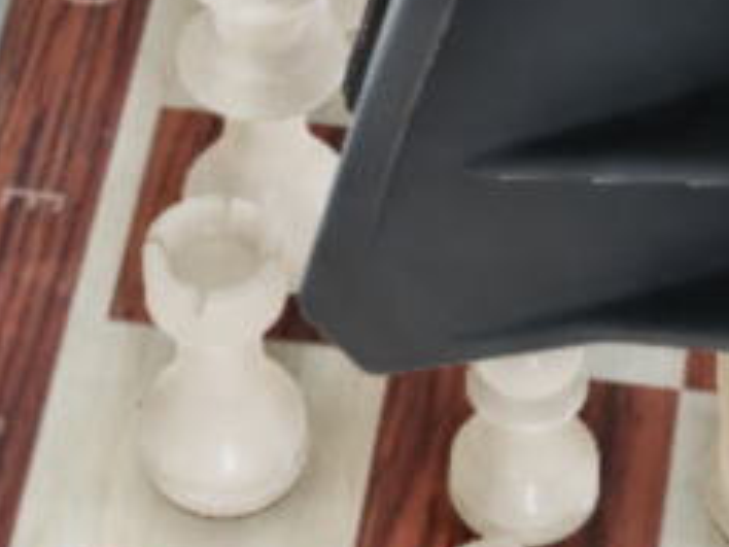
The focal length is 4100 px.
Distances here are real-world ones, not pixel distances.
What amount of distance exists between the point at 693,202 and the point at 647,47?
0.066ft

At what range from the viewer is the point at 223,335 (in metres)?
0.394

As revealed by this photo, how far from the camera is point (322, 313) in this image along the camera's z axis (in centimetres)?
37.6

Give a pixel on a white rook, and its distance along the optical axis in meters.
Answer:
(205,434), 0.408 meters

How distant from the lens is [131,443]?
422 millimetres

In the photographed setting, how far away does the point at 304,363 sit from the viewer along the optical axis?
428mm

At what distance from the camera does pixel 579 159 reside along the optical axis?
34.2 cm

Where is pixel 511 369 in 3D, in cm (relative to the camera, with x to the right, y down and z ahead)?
(1.4, 0.9, 39.4)

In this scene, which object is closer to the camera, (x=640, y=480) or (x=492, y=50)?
(x=492, y=50)

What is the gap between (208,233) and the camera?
15.71 inches

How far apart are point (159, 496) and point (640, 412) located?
0.050 metres

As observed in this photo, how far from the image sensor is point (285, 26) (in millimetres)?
408

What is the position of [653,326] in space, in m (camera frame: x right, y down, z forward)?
(0.025, 0.005, 0.358)

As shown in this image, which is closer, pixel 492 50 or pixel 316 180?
pixel 492 50

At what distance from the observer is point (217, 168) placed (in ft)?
1.405
